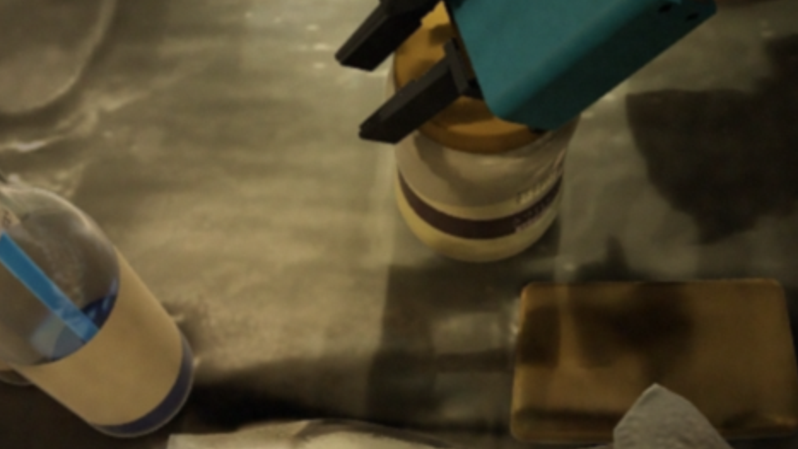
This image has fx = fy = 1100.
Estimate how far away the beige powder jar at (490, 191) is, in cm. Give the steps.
True span ≈ 9.7 cm
Edges: (398, 201), (565, 184)
Span in pixels = √((565 - 398)² + (201 - 184)²) = 168 px
Distance = focal length × true span / span in pixels = 1100 × 9.7 / 168 = 63.5 cm
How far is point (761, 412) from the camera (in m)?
0.59
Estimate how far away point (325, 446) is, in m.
0.60
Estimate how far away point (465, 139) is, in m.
0.54
